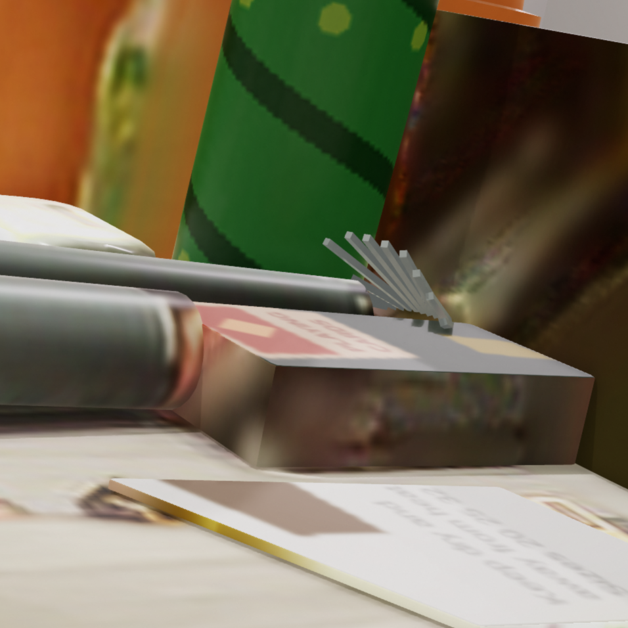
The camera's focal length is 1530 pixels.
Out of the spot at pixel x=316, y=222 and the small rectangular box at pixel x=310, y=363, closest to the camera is the small rectangular box at pixel x=310, y=363.
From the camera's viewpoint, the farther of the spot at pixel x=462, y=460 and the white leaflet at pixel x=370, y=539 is the spot at pixel x=462, y=460.
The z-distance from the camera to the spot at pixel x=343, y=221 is 40.4 centimetres.
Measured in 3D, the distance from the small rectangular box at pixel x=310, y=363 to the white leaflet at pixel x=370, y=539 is 5.2 centimetres.
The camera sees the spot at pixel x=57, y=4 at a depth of 44.6 centimetres.
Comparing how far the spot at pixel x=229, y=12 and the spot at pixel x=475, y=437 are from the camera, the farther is the spot at pixel x=229, y=12.
